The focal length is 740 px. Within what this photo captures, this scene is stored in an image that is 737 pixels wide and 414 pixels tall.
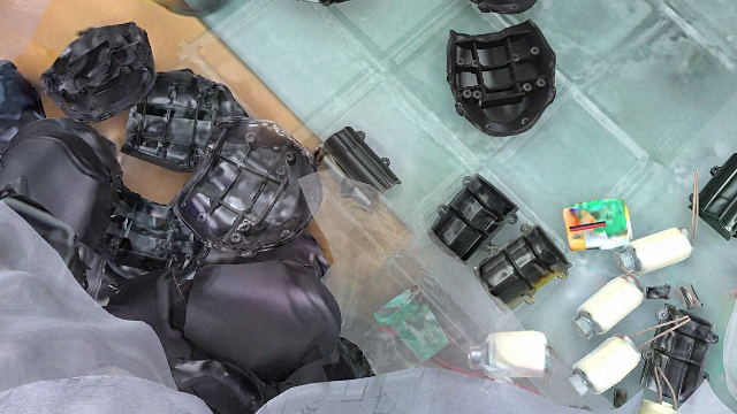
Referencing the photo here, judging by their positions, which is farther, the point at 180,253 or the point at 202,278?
the point at 180,253

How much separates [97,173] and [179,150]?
5.9 centimetres

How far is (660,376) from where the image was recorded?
0.339m

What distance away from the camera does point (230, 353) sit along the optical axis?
28.7cm

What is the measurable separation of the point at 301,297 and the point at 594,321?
5.31 inches

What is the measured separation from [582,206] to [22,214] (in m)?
0.243

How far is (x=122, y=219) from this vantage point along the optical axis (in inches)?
13.17

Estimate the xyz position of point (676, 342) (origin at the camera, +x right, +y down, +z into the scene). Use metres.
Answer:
(0.143, 0.063, 0.344)

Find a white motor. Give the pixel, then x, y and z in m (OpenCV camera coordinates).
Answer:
[612,306], at (0.109, 0.044, 0.330)

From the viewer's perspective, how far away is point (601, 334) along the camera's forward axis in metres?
0.338

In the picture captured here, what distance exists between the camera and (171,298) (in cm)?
29.2

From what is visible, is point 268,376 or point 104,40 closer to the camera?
point 268,376

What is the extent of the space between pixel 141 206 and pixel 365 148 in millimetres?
109

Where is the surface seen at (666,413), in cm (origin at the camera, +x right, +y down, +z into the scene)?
(13.1, 9.1, 32.5)

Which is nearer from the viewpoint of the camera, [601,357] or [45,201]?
[45,201]

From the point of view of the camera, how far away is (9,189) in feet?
0.863

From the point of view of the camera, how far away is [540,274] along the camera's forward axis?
1.137 ft

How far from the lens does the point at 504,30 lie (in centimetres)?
37.2
